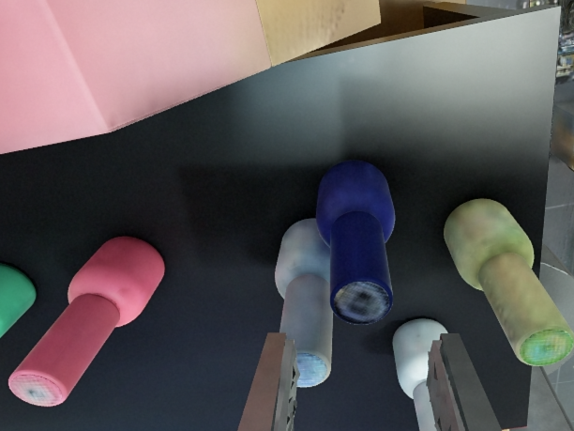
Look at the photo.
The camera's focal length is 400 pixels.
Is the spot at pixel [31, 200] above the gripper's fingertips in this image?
yes

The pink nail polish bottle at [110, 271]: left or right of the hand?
left

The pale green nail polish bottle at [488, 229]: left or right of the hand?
right

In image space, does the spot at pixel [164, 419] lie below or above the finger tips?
below

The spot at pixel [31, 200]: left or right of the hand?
left

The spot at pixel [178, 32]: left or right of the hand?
left

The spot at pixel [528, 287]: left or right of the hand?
right

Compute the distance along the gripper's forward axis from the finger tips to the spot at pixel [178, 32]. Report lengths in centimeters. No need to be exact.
4

